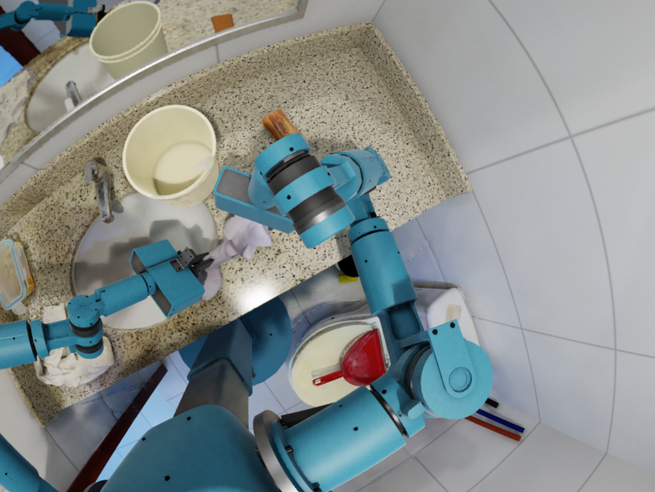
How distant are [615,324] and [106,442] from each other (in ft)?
4.901

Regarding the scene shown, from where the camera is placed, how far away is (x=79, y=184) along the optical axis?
0.581 m

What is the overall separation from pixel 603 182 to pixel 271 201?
597mm

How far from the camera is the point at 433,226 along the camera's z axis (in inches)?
39.91

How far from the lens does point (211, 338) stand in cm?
100.5

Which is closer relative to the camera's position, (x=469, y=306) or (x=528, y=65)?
(x=528, y=65)

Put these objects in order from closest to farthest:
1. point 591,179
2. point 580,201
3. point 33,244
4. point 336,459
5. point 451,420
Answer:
point 336,459 < point 591,179 < point 580,201 < point 33,244 < point 451,420

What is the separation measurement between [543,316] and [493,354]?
404 mm

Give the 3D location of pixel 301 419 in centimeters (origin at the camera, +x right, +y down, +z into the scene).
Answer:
(-3.6, 24.2, 36.4)

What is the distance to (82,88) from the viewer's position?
37.0 centimetres

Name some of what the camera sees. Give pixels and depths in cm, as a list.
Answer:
- chrome tap (103, 189): 54.6 cm
- red dustpan (361, 362): 123.2 cm
- cream tub (164, 164): 64.2 cm

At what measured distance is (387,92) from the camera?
803mm

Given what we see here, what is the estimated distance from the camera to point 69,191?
57.2 centimetres

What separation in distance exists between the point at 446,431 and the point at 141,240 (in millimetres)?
1455

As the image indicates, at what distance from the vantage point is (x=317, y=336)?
119.2 cm

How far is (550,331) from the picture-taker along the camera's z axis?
2.199 ft

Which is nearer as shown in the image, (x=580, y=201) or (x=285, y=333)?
(x=580, y=201)

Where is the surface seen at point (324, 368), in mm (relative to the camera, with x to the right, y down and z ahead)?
(-11, 523, 1194)
